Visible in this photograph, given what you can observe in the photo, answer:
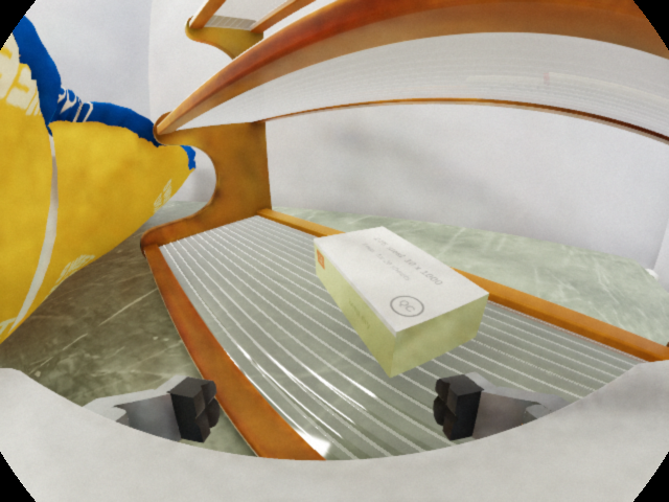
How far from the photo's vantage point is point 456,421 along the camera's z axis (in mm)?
65

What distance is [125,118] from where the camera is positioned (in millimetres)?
188

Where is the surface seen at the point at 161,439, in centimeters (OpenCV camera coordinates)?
(-3.1, 3.3, 3.2)

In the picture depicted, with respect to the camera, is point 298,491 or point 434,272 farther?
point 434,272

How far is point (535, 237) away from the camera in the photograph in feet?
1.073

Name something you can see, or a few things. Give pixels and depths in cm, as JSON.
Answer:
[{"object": "small white box", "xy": [392, 309], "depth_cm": 11.6}]

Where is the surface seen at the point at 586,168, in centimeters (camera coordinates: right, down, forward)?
(36.3, -11.8, 25.1)

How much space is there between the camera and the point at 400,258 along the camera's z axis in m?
0.160

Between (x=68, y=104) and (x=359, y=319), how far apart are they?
25.6 cm

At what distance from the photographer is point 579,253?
0.887 feet

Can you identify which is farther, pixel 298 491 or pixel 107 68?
pixel 107 68

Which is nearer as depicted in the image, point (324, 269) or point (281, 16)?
point (324, 269)

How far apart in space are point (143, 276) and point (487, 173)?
18.23 inches

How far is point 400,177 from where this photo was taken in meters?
0.388

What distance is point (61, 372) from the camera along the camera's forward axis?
11.1cm

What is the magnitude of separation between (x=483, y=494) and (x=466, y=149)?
15.45 inches

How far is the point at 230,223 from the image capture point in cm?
34.1

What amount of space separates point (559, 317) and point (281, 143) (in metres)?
0.466
